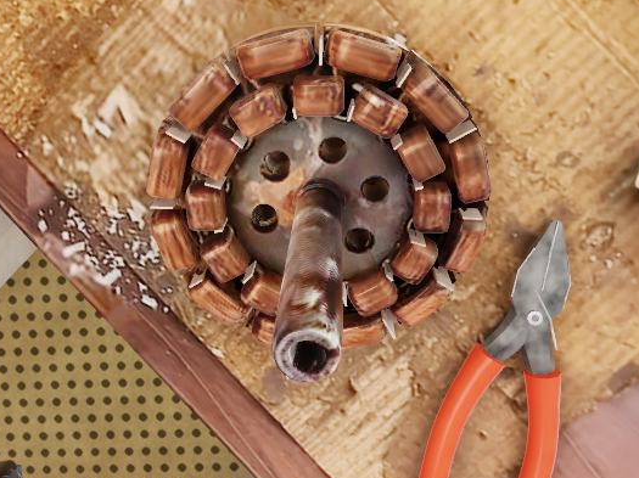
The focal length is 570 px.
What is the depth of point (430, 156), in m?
0.196
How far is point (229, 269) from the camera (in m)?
0.213
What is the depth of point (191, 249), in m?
0.216
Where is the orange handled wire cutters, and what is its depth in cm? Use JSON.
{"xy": [547, 259], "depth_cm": 24.3}
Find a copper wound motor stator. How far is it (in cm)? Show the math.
Pixel: (258, 80)
Endpoints: (216, 56), (421, 321)
Span in pixels = √((421 - 216)² + (321 - 56)²) = 335 px
Real span ≈ 12.6 cm
Distance = focal length · real span / span in pixels = 570 · 12.6 / 335 = 21.4 cm
